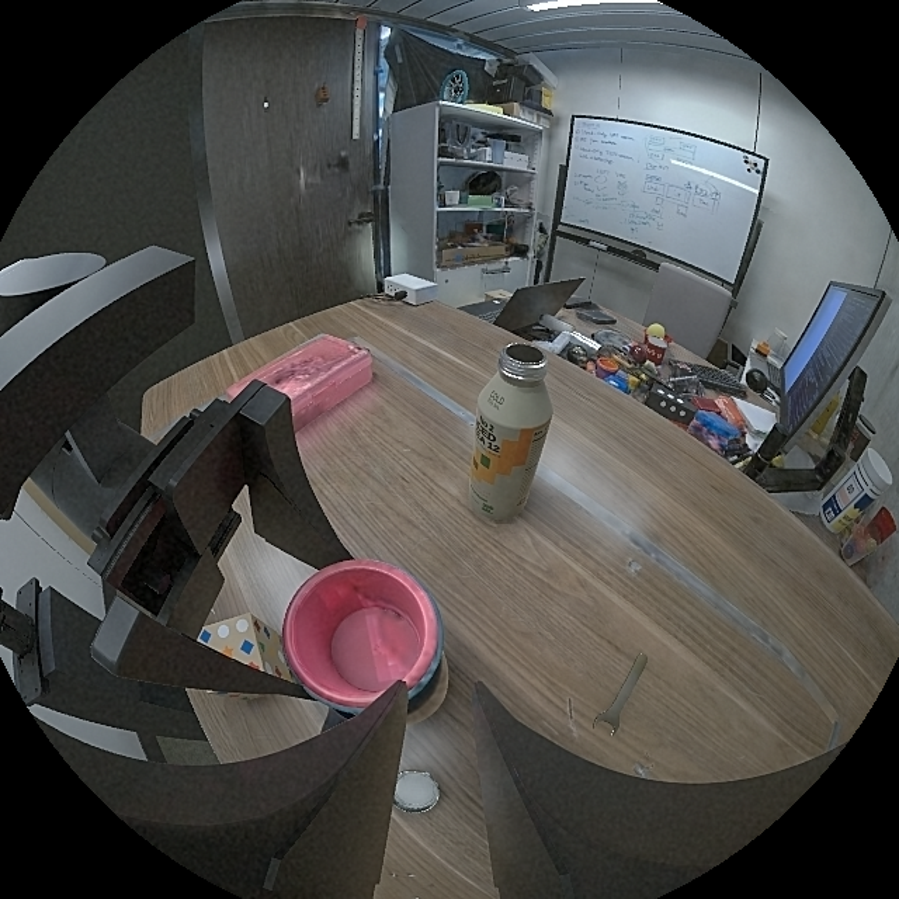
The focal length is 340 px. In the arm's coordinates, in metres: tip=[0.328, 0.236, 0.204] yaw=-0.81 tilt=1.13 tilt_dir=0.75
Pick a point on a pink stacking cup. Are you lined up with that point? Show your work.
Pink stacking cup: at (374, 634)
Spot straight below the gripper: (440, 704)
Offset right in the picture ≈ -0.037 m
Offset up in the picture ≈ 0.035 m
Picture right, in the arm's axes = (cos(yaw), sin(yaw)) = (cos(-0.81), sin(-0.81)) = (0.689, -0.724)
Picture up, in the arm's axes = (-sin(yaw), cos(yaw)) = (0.724, 0.689)
Move = offset right * picture right + offset up * picture up = -0.037 * (0.689, -0.724) + 0.035 * (0.724, 0.689) = (0.000, 0.051) m
New position = tip + move = (0.328, 0.236) + (0.000, 0.051) = (0.328, 0.287) m
Distance to move = sqrt(0.000^2 + 0.051^2) = 0.051 m
Lined up (within 0.02 m)? 0.051 >= 0.02, so no
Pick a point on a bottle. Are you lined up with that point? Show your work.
Bottle: at (500, 474)
Spot straight below the gripper: (440, 704)
Offset right in the picture ≈ 0.051 m
Offset up in the picture ≈ 0.188 m
Picture right, in the arm's axes = (cos(yaw), sin(yaw)) = (cos(-0.81), sin(-0.81)) = (0.689, -0.724)
Picture up, in the arm's axes = (-sin(yaw), cos(yaw)) = (0.724, 0.689)
Move = offset right * picture right + offset up * picture up = 0.051 * (0.689, -0.724) + 0.188 * (0.724, 0.689) = (0.171, 0.093) m
New position = tip + move = (0.328, 0.236) + (0.171, 0.093) = (0.499, 0.329) m
Distance to move = sqrt(0.171^2 + 0.093^2) = 0.195 m
Lined up (within 0.02 m)? 0.195 >= 0.02, so no
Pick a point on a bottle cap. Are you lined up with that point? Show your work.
Bottle cap: at (412, 788)
Spot straight below the gripper: (440, 704)
Offset right in the picture ≈ -0.021 m
Offset up in the picture ≈ -0.077 m
Picture right, in the arm's axes = (cos(yaw), sin(yaw)) = (cos(-0.81), sin(-0.81)) = (0.689, -0.724)
Picture up, in the arm's axes = (-sin(yaw), cos(yaw)) = (0.724, 0.689)
Move = offset right * picture right + offset up * picture up = -0.021 * (0.689, -0.724) + (-0.077) * (0.724, 0.689) = (-0.070, -0.038) m
New position = tip + move = (0.328, 0.236) + (-0.070, -0.038) = (0.258, 0.198) m
Distance to move = sqrt((-0.070)^2 + (-0.038)^2) = 0.080 m
Lined up (within 0.02 m)? 0.080 >= 0.02, so no
